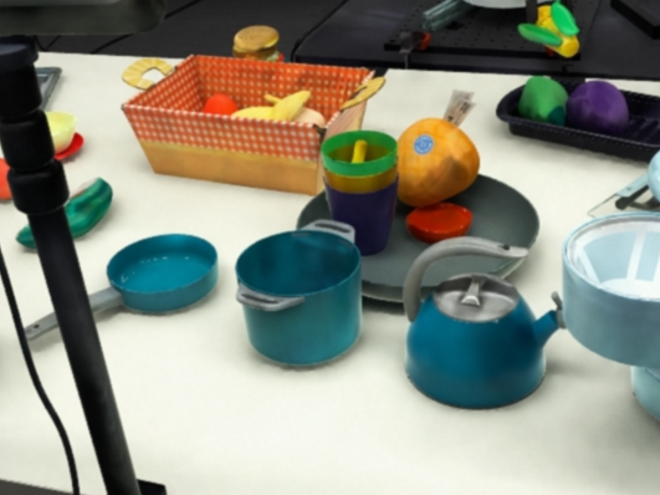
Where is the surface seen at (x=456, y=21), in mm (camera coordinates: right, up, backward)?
(204, 363, -1622)

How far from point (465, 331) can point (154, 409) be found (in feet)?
0.903

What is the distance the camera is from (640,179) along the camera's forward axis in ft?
3.515

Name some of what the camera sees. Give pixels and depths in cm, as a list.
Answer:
- light blue toy appliance (650, 337): 64.5 cm
- teal kettle (476, 368): 82.3 cm
- teal pot (305, 274): 97.5 cm

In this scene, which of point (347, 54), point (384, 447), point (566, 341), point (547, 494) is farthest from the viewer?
point (347, 54)

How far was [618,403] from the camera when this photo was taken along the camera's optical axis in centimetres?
83.6

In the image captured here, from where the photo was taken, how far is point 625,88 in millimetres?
1395

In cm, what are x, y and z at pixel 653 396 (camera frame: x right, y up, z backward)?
(25.7, -11.8, -80.2)

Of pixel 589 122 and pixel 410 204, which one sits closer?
pixel 410 204

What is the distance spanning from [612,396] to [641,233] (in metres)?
0.184

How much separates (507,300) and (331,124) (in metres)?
0.369

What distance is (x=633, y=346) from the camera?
0.653 meters

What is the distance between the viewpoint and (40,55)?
5.513ft

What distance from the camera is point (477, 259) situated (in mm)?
1031

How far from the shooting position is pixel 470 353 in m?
0.823

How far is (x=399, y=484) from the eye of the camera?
30.43 inches

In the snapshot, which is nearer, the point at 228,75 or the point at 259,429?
the point at 259,429

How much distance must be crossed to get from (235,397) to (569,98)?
0.620 m
